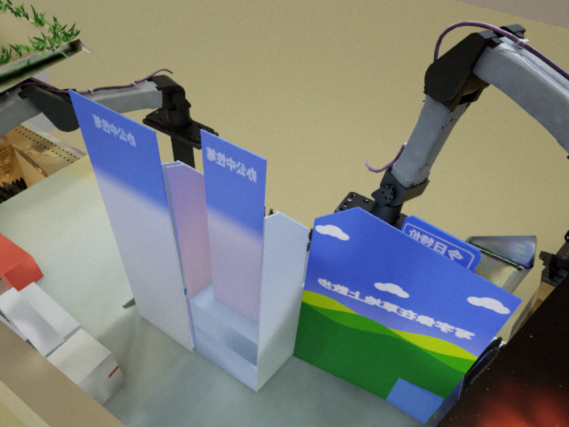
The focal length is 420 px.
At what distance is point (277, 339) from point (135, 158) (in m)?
0.325

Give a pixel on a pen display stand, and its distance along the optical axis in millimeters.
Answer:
(430,301), 486 millimeters

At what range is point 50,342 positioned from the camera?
62.0cm

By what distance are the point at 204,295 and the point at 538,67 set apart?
1.810 ft

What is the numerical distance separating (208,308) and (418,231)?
0.310 m

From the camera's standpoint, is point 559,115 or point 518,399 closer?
point 518,399

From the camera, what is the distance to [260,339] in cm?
55.2

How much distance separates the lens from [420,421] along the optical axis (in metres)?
0.651

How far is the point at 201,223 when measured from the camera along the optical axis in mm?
529

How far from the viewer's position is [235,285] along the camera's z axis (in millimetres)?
550

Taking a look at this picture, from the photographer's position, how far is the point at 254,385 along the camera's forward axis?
2.144 ft

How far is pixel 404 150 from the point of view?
80.5cm

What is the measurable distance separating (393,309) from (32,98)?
79.6 cm

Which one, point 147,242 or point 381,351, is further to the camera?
point 381,351

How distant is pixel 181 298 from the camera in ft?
1.957

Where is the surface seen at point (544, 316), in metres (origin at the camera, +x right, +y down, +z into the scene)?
(0.235, 0.093, 0.379)

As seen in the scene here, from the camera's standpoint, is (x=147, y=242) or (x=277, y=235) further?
(x=147, y=242)

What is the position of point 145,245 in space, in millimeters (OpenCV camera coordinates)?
(-185, 42, 560)
